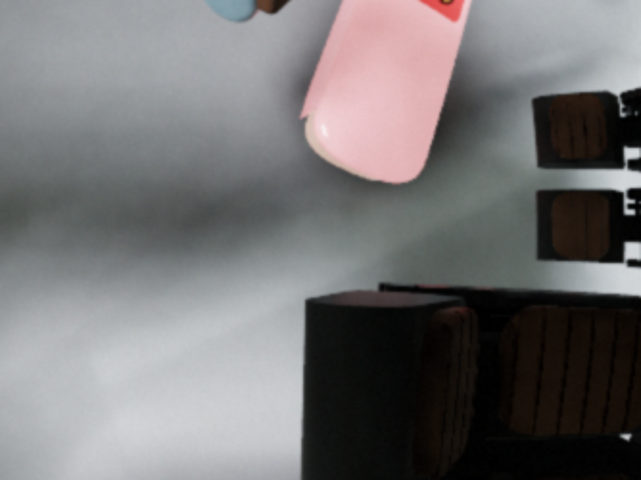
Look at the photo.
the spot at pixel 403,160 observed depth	15.8 centimeters
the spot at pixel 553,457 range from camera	6.3 centimeters
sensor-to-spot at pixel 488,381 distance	6.2 centimeters
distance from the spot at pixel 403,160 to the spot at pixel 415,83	2.7 centimeters
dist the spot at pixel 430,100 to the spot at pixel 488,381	12.0 centimeters
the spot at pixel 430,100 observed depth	16.1 centimeters
